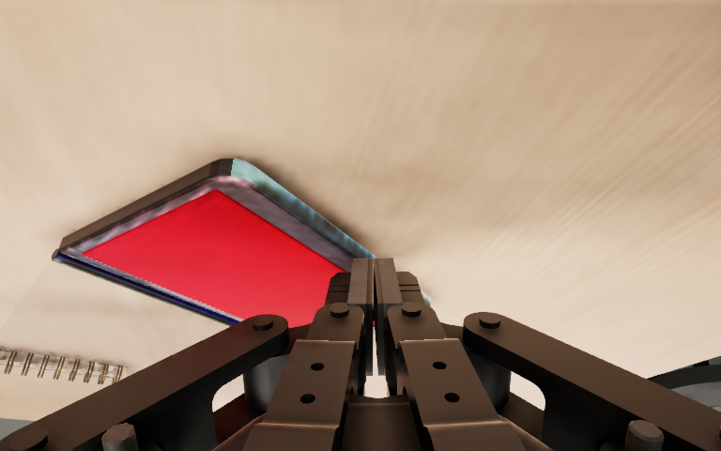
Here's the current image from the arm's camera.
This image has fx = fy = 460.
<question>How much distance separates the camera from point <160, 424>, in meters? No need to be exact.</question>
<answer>Its depth is about 0.08 meters.</answer>
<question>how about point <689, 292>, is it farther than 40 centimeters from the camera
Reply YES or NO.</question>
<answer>NO</answer>
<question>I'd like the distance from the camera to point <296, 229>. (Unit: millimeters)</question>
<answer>About 143 millimeters.</answer>
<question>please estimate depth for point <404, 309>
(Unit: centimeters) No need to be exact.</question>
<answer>Approximately 11 centimeters.</answer>
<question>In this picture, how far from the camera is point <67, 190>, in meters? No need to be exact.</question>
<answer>Looks like 0.14 meters.</answer>
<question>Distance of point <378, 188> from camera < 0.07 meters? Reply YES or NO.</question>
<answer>NO</answer>
